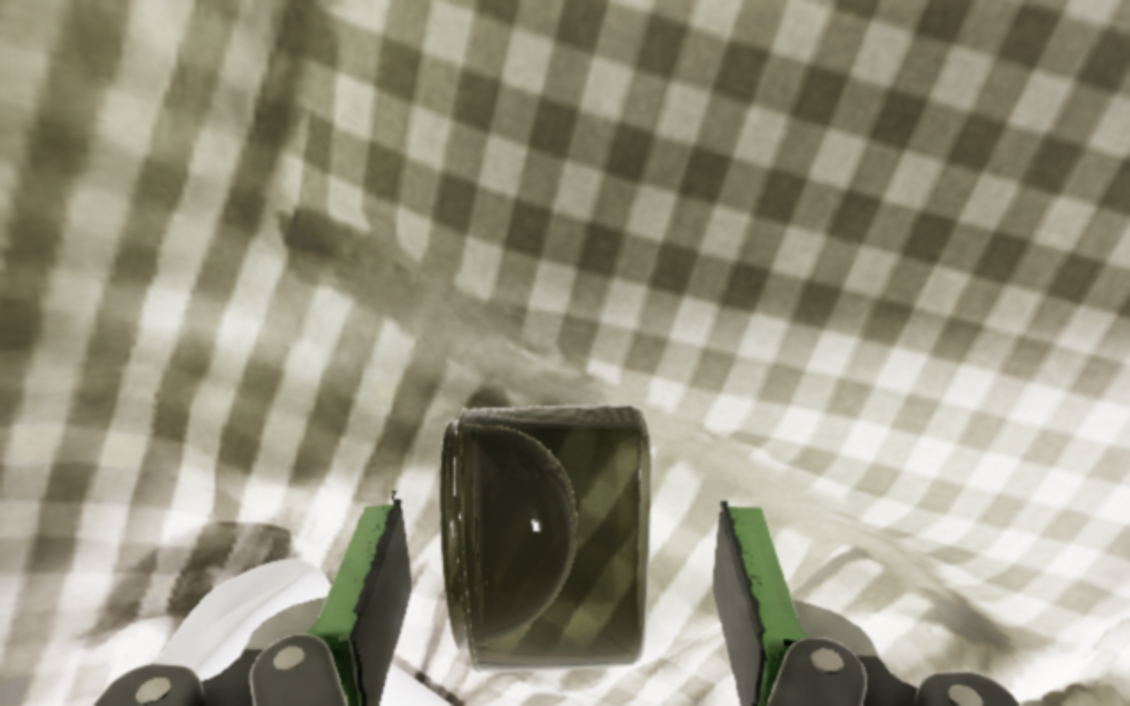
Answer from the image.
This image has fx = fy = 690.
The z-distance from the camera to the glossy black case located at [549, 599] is 0.166 meters.
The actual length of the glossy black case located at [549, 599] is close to 0.070 meters.
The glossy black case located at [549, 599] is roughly 0.048 meters across.
